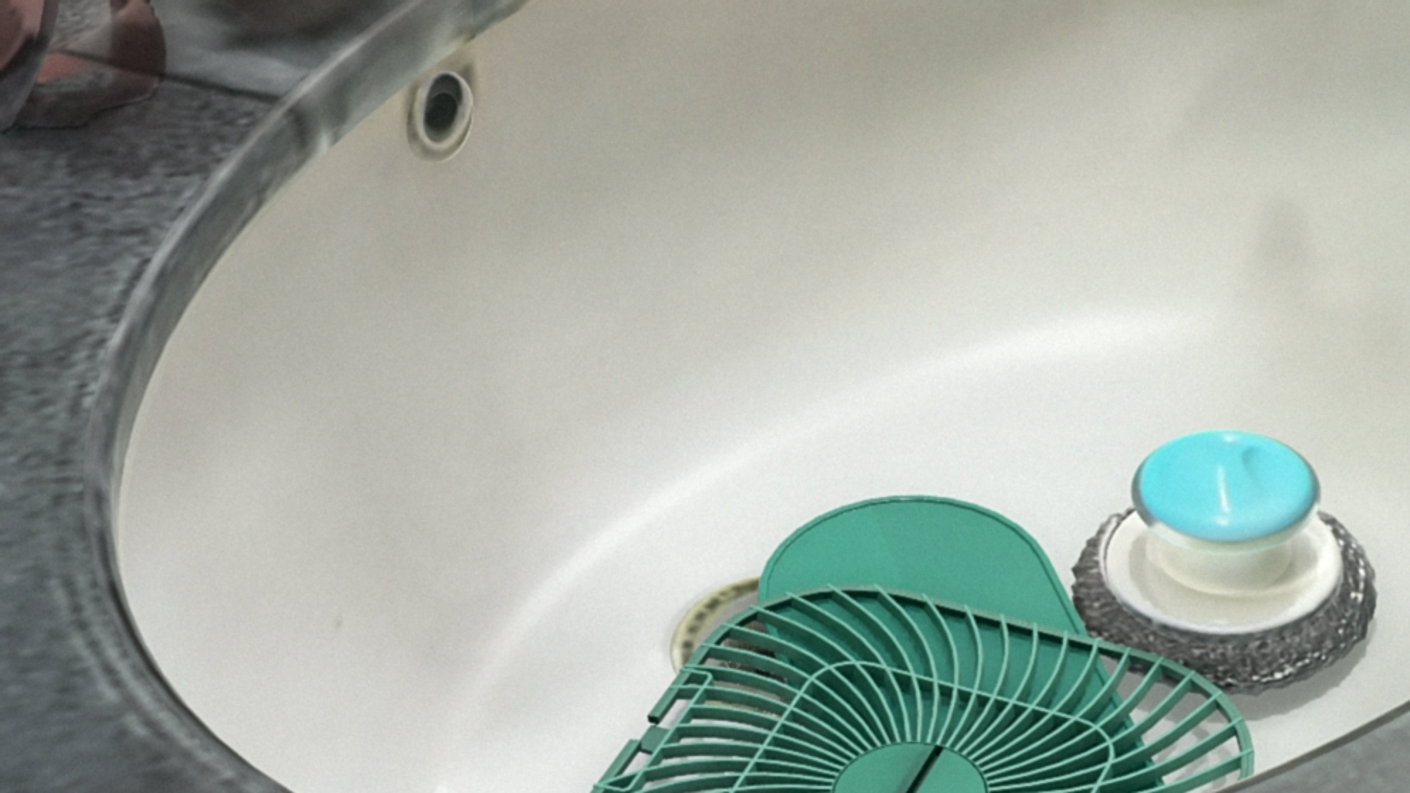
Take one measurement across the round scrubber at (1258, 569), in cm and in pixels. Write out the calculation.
True span ≈ 8.1 cm
Edges: (1123, 512), (1373, 618)
Span in pixels = √((1373 - 1123)² + (618 - 512)²) = 272 px
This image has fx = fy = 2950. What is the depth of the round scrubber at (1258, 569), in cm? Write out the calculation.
Distance from the camera = focal length × true span / span in pixels = 2950 × 8.1 / 272 = 87.8 cm
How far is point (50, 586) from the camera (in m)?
0.597
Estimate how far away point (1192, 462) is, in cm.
84.4
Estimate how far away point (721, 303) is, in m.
0.933
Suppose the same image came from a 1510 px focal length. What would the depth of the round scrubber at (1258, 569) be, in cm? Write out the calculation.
Distance from the camera = focal length × true span / span in pixels = 1510 × 8.1 / 272 = 45.0 cm
